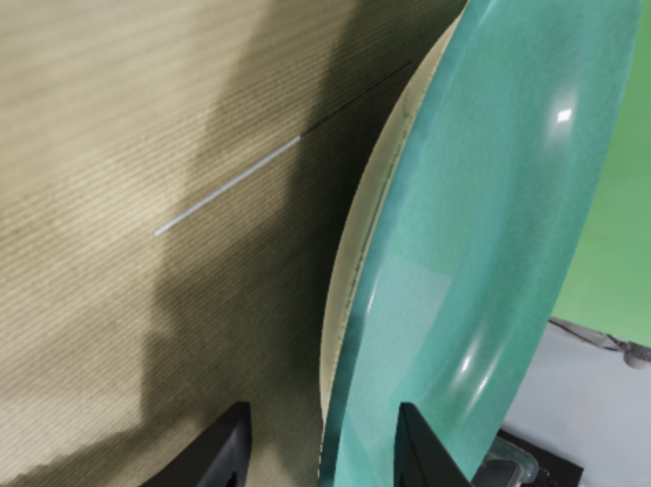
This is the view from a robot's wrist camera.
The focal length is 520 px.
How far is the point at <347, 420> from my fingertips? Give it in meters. about 0.062 meters
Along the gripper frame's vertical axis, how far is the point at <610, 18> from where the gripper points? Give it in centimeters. up by 7.3 centimeters
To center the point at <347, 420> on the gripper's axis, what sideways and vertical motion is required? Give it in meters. right by 0.003 meters; down by 0.043 meters
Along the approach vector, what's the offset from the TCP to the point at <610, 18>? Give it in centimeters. about 15.0 centimeters
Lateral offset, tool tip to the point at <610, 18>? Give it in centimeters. right by 10.3 centimeters
